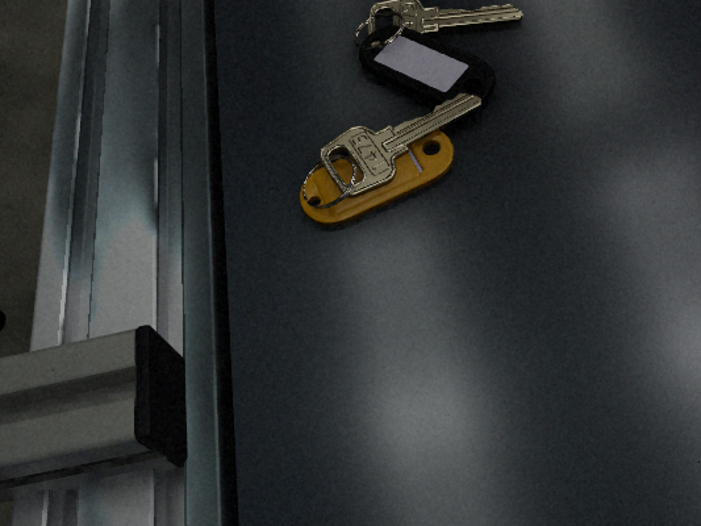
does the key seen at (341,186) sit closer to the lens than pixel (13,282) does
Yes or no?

yes

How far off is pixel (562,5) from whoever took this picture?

~10 inches

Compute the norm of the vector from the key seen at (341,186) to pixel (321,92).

~2 inches

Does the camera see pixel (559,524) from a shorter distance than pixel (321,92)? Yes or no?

yes

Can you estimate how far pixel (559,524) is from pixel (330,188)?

~4 inches

